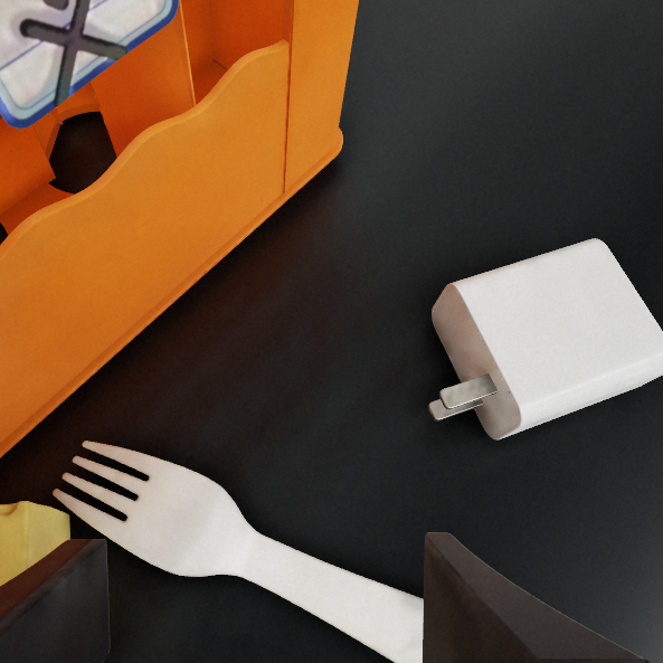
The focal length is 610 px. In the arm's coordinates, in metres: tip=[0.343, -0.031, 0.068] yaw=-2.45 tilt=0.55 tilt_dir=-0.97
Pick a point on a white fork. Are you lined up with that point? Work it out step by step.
White fork: pixel (182, 508)
Where the gripper would land: (259, 589)
Gap right in the image ≈ -0.020 m
Gap up in the image ≈ 0.019 m
Image right, in the arm's axes = (cos(yaw), sin(yaw)) = (cos(-2.45), sin(-2.45)) = (-0.770, -0.638)
Image up, in the arm's axes = (-sin(yaw), cos(yaw)) = (0.638, -0.770)
Move = gap right × image right + gap up × image up = -0.020 × (-0.770, -0.638) + 0.019 × (0.638, -0.770) = (0.028, -0.002) m
Target = tip + move = (0.343, -0.031) + (0.028, -0.002) = (0.371, -0.033) m
Length of the move = √(0.028² + (-0.002)²) = 0.028 m
Lined up (within 0.02 m)? 0.028 ≥ 0.02, so no
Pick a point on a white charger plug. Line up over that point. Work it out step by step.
White charger plug: pixel (551, 357)
Where the gripper would land: (259, 589)
Gap right in the image ≈ 0.078 m
Gap up in the image ≈ 0.058 m
Image right, in the arm's axes = (cos(yaw), sin(yaw)) = (cos(-2.45), sin(-2.45)) = (-0.770, -0.638)
Image up, in the arm's axes = (-sin(yaw), cos(yaw)) = (0.638, -0.770)
Move = gap right × image right + gap up × image up = 0.078 × (-0.770, -0.638) + 0.058 × (0.638, -0.770) = (-0.023, -0.094) m
Target = tip + move = (0.343, -0.031) + (-0.023, -0.094) = (0.320, -0.125) m
Length of the move = √((-0.023)² + (-0.094)²) = 0.097 m
Lined up to begin with (within 0.02 m)? 0.097 ≥ 0.02, so no
